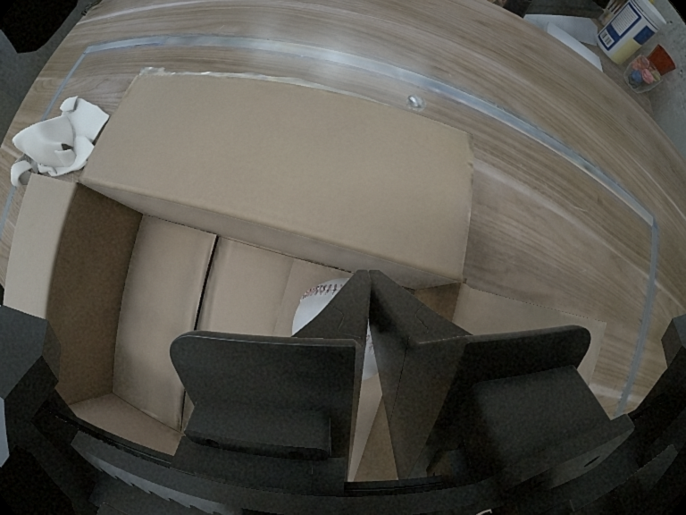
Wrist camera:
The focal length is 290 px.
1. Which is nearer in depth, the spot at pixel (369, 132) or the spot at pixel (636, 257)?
spot at pixel (369, 132)
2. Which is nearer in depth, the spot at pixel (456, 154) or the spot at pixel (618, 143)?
spot at pixel (456, 154)
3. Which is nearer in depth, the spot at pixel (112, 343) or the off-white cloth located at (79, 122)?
spot at pixel (112, 343)
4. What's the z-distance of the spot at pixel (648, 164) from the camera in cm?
26.3
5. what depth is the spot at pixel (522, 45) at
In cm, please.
27.9
